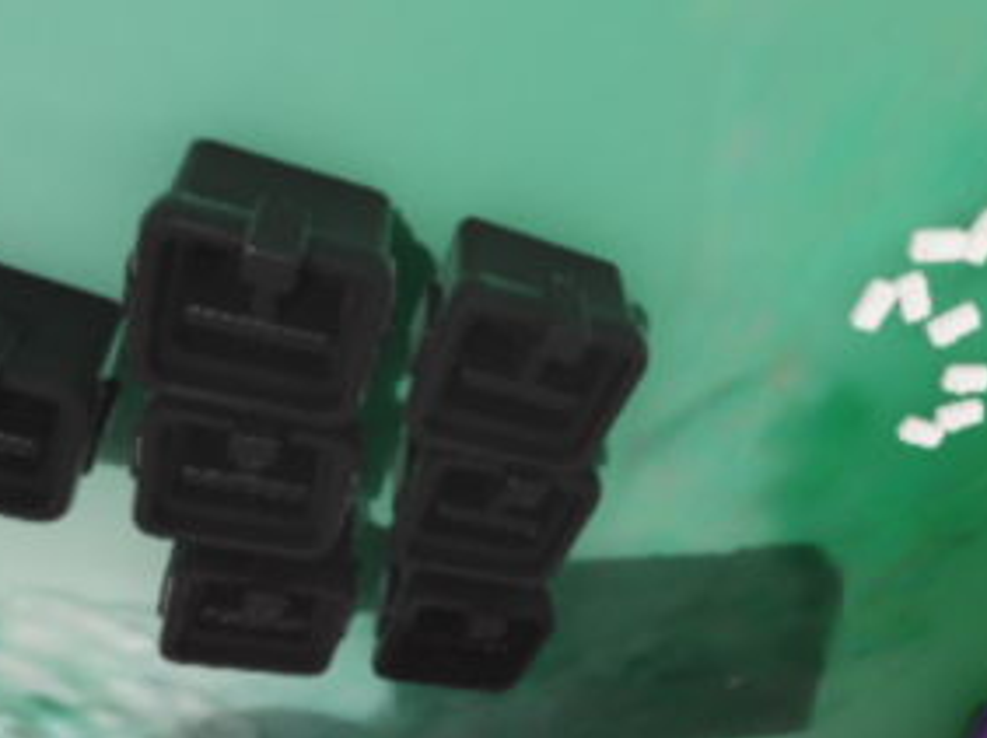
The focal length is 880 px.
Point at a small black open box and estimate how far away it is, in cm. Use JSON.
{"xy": [509, 508], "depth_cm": 15.0}
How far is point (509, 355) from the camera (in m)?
0.133
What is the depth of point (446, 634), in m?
0.169
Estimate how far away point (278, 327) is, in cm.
11.7
